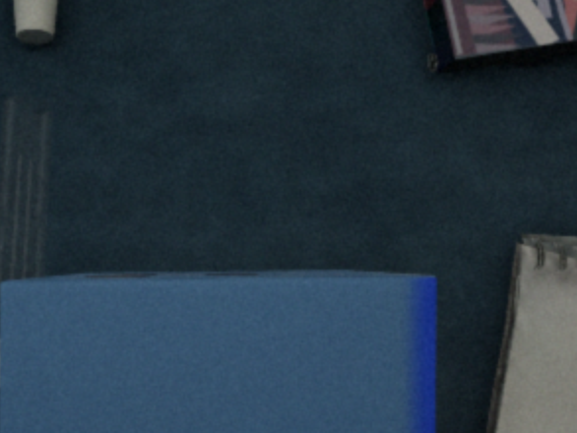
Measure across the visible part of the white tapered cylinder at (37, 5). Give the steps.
Real size ≈ 1.7 cm
Endpoints: (13, 5), (56, 5)
Apparent size = 56 − 13 = 43 px
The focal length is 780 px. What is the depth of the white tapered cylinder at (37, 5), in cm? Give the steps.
Distance from the camera = focal length × real size / apparent size = 780 × 1.7 / 43 = 30.8 cm
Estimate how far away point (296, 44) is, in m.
0.335
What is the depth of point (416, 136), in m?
0.322
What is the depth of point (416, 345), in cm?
12.6
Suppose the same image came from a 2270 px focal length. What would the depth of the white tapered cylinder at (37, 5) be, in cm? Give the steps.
Distance from the camera = focal length × real size / apparent size = 2270 × 1.7 / 43 = 89.7 cm
